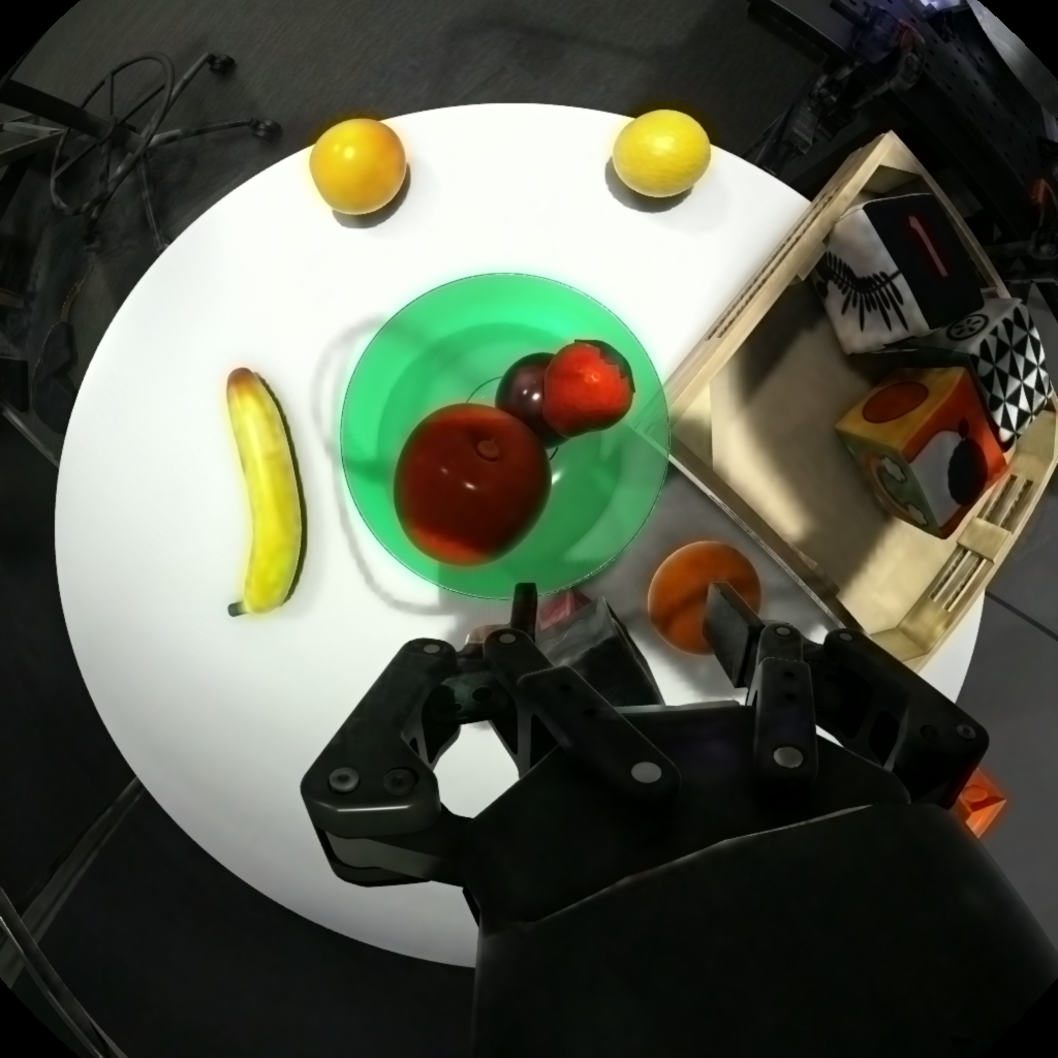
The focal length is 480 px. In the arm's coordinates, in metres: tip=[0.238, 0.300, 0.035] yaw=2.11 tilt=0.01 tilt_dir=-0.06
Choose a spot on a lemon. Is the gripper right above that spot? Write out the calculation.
Lemon: at (666, 166)
Spot straight below the gripper: (596, 531)
Offset right in the image ~ 0.038 m
Offset up in the image ~ 0.201 m
Image right, in the arm's axes = (cos(yaw), sin(yaw)) = (cos(2.11), sin(2.11)) = (-0.513, 0.858)
Image up, in the arm's axes = (-sin(yaw), cos(yaw)) = (-0.858, -0.513)
Move = offset right * image right + offset up * image up = 0.038 * (-0.513, 0.858) + 0.201 * (-0.858, -0.513) = (-0.192, -0.071) m
New position = tip + move = (0.238, 0.300) + (-0.192, -0.071) = (0.046, 0.229) m
Distance to move = sqrt((-0.192)**2 + (-0.071)**2) = 0.205 m
Lined up (within 0.02 m)? 0.205 >= 0.02, so no
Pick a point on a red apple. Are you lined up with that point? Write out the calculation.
Red apple: at (463, 478)
Spot straight below the gripper: (596, 531)
Offset right in the image ~ -0.060 m
Offset up in the image ~ 0.037 m
Image right, in the arm's axes = (cos(yaw), sin(yaw)) = (cos(2.11), sin(2.11)) = (-0.513, 0.858)
Image up, in the arm's axes = (-sin(yaw), cos(yaw)) = (-0.858, -0.513)
Move = offset right * image right + offset up * image up = -0.060 * (-0.513, 0.858) + 0.037 * (-0.858, -0.513) = (-0.001, -0.070) m
New position = tip + move = (0.238, 0.300) + (-0.001, -0.070) = (0.237, 0.230) m
Distance to move = sqrt((-0.001)**2 + (-0.070)**2) = 0.070 m
Lined up (within 0.02 m)? 0.070 >= 0.02, so no
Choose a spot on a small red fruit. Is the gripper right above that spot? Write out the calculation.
Small red fruit: at (599, 401)
Spot straight below the gripper: (596, 531)
Offset right in the image ~ -0.005 m
Offset up in the image ~ 0.068 m
Image right, in the arm's axes = (cos(yaw), sin(yaw)) = (cos(2.11), sin(2.11)) = (-0.513, 0.858)
Image up, in the arm's axes = (-sin(yaw), cos(yaw)) = (-0.858, -0.513)
Move = offset right * image right + offset up * image up = -0.005 * (-0.513, 0.858) + 0.068 * (-0.858, -0.513) = (-0.056, -0.039) m
New position = tip + move = (0.238, 0.300) + (-0.056, -0.039) = (0.182, 0.261) m
Distance to move = sqrt((-0.056)**2 + (-0.039)**2) = 0.068 m
Lined up (within 0.02 m)? 0.068 >= 0.02, so no
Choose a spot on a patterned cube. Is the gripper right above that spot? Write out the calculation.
Patterned cube: at (913, 439)
Spot straight below the gripper: (596, 531)
Offset right in the image ~ 0.177 m
Offset up in the image ~ 0.063 m
Image right, in the arm's axes = (cos(yaw), sin(yaw)) = (cos(2.11), sin(2.11)) = (-0.513, 0.858)
Image up, in the arm's axes = (-sin(yaw), cos(yaw)) = (-0.858, -0.513)
Move = offset right * image right + offset up * image up = 0.177 * (-0.513, 0.858) + 0.063 * (-0.858, -0.513) = (-0.145, 0.120) m
New position = tip + move = (0.238, 0.300) + (-0.145, 0.120) = (0.093, 0.420) m
Distance to move = sqrt((-0.145)**2 + 0.120**2) = 0.188 m
Lined up (within 0.02 m)? 0.188 >= 0.02, so no
